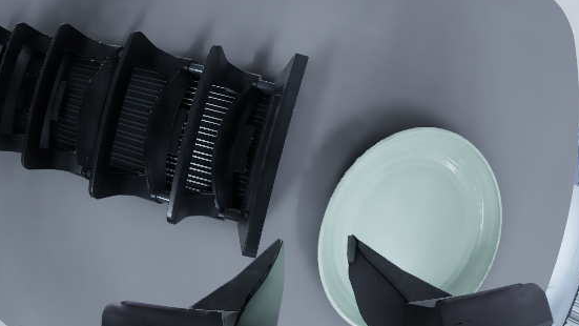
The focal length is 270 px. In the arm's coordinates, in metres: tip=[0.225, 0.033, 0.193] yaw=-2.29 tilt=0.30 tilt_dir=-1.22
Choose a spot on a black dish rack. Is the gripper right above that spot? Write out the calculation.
Black dish rack: pixel (44, 92)
Spot straight below the gripper: (291, 209)
Gap right in the image ≈ -0.183 m
Gap up in the image ≈ 0.095 m
Image right, in the arm's axes = (cos(yaw), sin(yaw)) = (cos(-2.29), sin(-2.29)) = (-0.659, -0.752)
Image up, in the arm's axes = (-sin(yaw), cos(yaw)) = (0.752, -0.659)
Move = gap right × image right + gap up × image up = -0.183 × (-0.659, -0.752) + 0.095 × (0.752, -0.659) = (0.192, 0.075) m
Target = tip + move = (0.225, 0.033) + (0.192, 0.075) = (0.417, 0.108) m
Length of the move = √(0.192² + 0.075²) = 0.206 m
Lined up (within 0.02 m)? 0.206 ≥ 0.02, so no
